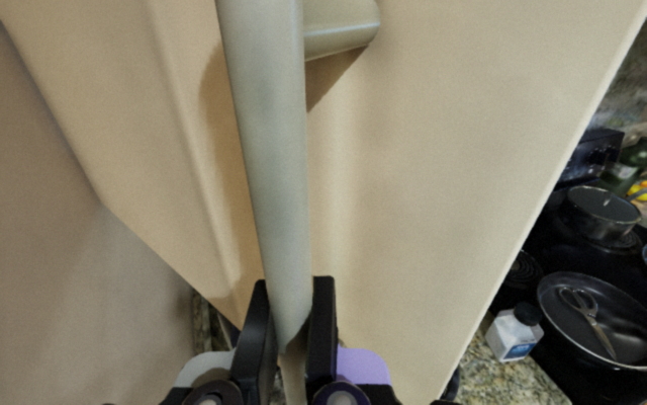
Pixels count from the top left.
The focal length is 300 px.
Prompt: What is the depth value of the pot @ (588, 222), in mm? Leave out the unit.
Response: 1045

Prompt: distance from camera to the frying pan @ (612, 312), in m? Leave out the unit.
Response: 0.837

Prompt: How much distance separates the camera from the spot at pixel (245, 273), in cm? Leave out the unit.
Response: 17.3

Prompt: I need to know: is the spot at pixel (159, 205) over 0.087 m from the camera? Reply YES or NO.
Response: YES

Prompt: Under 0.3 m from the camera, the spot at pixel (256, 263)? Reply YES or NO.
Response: YES

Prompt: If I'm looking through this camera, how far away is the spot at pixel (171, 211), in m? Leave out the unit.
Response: 0.206

